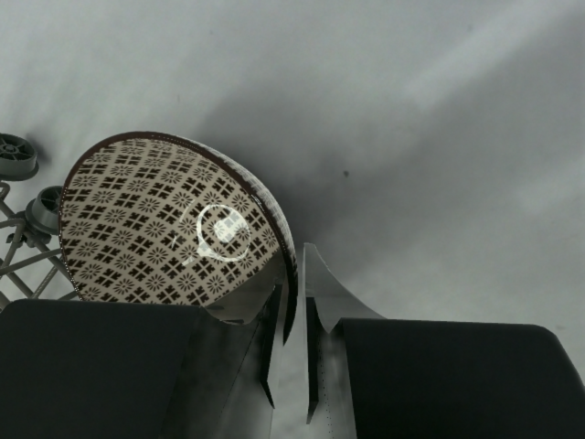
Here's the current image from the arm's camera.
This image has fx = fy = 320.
straight-line distance the surface at (x=350, y=437) to the surface at (x=288, y=270): 89 mm
straight-line distance the surface at (x=416, y=86) to the grey metal dish rack @ (x=17, y=160): 245 mm
straight-line distance the surface at (x=578, y=291) to the surface at (x=159, y=267): 209 mm
